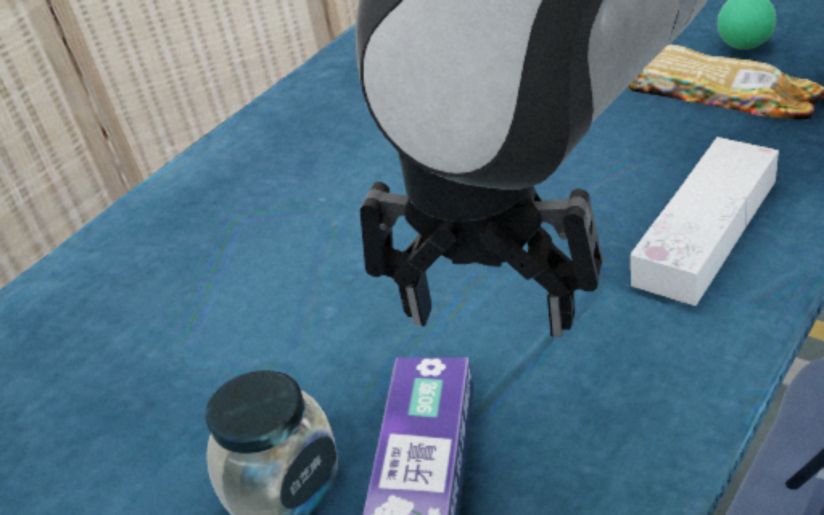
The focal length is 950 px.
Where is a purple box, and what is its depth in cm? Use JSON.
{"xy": [433, 435], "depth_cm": 68.7}
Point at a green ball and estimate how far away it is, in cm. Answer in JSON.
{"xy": [747, 32], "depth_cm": 105.6}
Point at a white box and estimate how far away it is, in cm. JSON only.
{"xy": [713, 229], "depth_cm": 80.8}
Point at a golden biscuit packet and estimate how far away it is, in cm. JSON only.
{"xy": [696, 84], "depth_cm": 102.1}
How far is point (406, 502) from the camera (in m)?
0.645
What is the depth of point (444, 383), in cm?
72.4
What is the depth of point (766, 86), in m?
0.980
